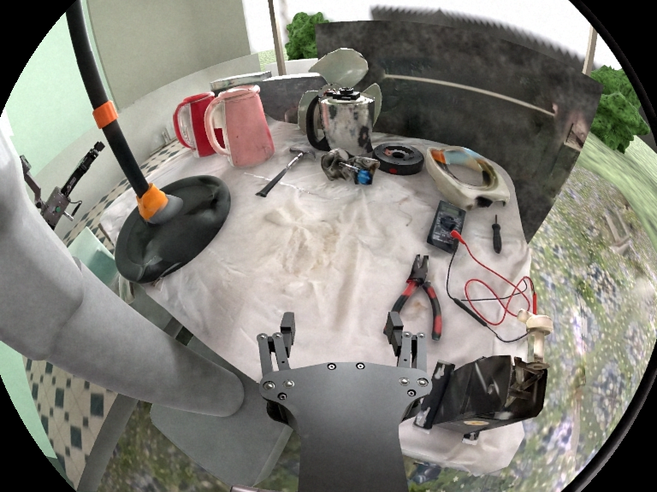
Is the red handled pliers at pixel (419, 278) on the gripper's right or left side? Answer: right
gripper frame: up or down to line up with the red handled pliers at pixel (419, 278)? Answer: down
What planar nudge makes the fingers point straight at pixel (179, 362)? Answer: left 0.312 m / down 0.248 m
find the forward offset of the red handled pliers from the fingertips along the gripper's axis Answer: 0.215 m
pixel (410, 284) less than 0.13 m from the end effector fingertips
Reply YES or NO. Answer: NO
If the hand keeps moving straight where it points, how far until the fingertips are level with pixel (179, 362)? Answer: 0.130 m
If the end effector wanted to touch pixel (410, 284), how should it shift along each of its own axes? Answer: right 0.131 m / down 0.096 m / forward 0.206 m
